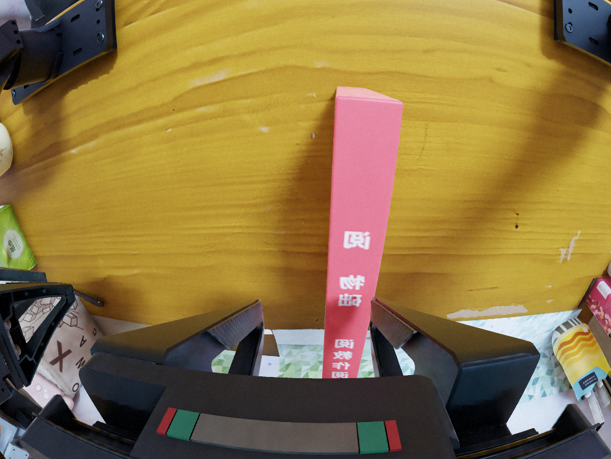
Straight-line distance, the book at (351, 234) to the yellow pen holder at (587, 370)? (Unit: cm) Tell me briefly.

roughly 48.3 centimetres

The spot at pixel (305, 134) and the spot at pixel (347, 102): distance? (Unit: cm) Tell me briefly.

About 16.7 centimetres.

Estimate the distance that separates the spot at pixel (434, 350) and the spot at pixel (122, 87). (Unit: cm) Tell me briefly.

It's about 34.2 centimetres.

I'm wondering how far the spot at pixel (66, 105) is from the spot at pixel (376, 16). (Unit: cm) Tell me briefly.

About 35.6 centimetres.

